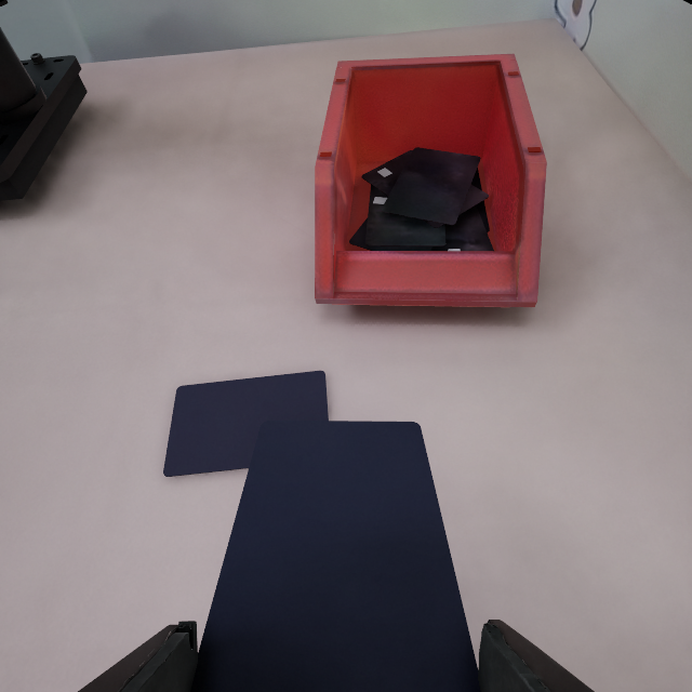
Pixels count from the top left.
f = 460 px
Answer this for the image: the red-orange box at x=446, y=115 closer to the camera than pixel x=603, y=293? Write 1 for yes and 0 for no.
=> 0
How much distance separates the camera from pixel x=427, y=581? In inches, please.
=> About 4.1 inches
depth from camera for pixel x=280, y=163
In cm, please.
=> About 39.4 centimeters
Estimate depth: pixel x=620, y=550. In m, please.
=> About 0.198 meters
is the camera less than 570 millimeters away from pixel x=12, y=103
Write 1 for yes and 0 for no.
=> 1
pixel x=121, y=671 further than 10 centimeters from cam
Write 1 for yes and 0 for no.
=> 0
